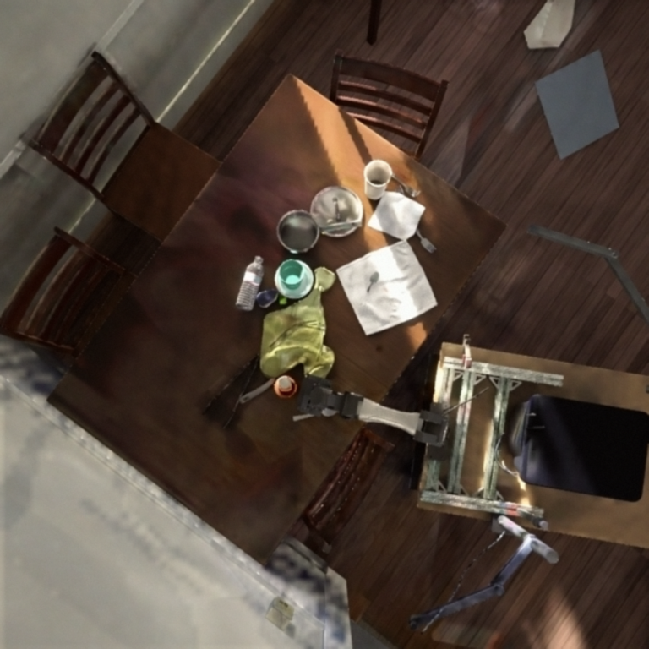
| point (129, 505) depth value (cm) | 215 |
| the white paper towel at (399, 299) camera distance (cm) | 256 |
| the chair at (55, 248) z-depth (cm) | 244 |
| foreground pick, point (21, 275) vs point (237, 356) | point (237, 356) |
